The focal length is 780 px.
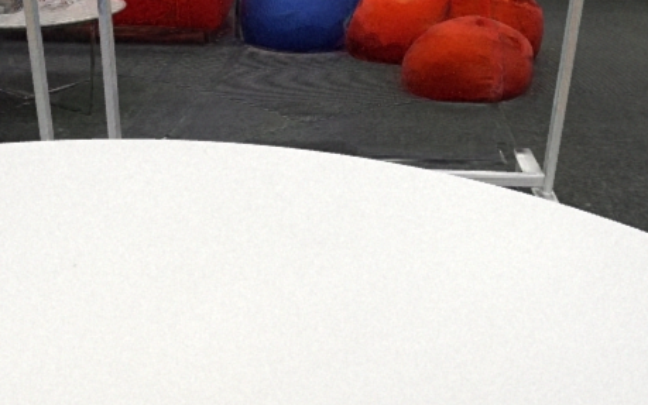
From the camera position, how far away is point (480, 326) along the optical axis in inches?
20.34

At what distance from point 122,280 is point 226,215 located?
13.0 centimetres

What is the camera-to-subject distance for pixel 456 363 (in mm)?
479

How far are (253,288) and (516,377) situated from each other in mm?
189

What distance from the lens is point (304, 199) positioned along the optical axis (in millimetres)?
695

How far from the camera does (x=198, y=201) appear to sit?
2.246 feet

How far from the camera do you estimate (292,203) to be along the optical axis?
2.249 ft

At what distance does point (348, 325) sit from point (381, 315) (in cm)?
2.7

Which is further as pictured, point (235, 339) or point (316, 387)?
point (235, 339)

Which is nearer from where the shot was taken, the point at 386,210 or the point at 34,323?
the point at 34,323

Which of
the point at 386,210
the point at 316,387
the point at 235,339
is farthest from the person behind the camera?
the point at 386,210

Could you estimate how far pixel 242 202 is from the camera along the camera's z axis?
26.96 inches

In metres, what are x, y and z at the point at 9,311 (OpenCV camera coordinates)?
(-0.213, 0.074, 0.513)

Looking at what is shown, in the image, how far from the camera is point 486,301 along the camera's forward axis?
0.55 meters

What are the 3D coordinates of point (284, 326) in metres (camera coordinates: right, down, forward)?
(-0.026, 0.082, 0.508)

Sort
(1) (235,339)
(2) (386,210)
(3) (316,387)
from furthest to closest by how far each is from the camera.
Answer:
(2) (386,210) → (1) (235,339) → (3) (316,387)

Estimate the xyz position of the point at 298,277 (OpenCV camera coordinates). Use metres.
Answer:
(-0.019, 0.055, 0.567)

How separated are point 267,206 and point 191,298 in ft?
0.53

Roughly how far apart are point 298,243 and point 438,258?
109 mm

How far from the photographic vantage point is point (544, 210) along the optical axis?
2.266 ft

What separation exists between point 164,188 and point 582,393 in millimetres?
407

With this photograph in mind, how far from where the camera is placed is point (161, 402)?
43.4 cm
